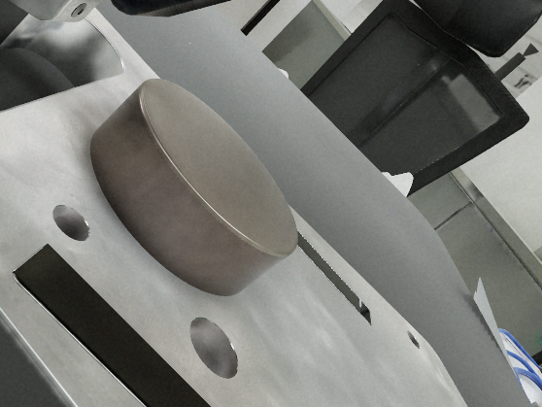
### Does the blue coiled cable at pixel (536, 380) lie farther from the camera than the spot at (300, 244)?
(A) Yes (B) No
A

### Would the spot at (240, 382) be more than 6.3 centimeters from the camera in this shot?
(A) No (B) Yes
B

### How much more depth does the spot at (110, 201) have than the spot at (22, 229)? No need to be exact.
3 centimeters

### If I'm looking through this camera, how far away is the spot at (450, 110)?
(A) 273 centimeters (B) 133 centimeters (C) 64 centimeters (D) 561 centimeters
B

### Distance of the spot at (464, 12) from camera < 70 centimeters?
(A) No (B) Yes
A

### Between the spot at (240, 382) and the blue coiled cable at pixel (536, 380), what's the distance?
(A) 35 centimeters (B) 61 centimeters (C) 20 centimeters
B

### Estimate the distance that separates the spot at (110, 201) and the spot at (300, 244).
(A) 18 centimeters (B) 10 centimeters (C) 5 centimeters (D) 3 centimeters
B

